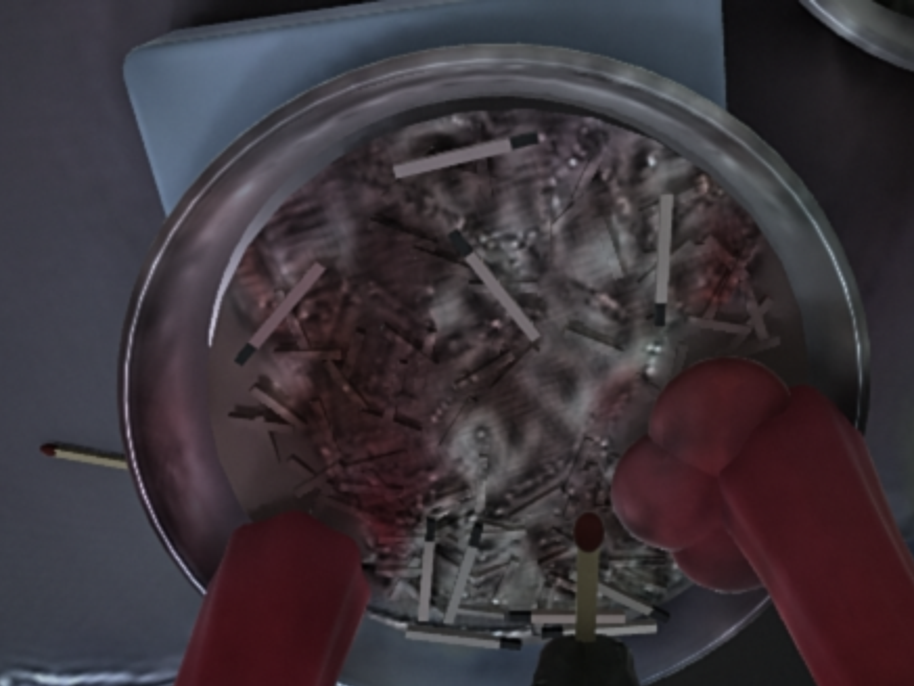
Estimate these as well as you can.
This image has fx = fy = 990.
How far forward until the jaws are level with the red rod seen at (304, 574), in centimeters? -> 6.1
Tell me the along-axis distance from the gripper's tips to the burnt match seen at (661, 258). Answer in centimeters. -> 9.4
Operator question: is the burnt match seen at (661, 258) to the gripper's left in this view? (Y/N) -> N.
